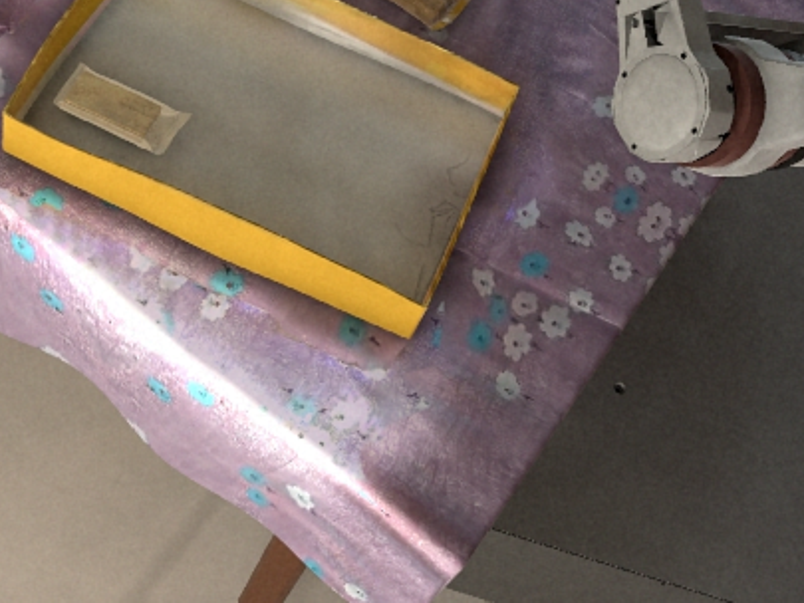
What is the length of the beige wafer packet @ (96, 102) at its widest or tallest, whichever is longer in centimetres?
8.9 cm.
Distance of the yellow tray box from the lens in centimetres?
99.5 cm.
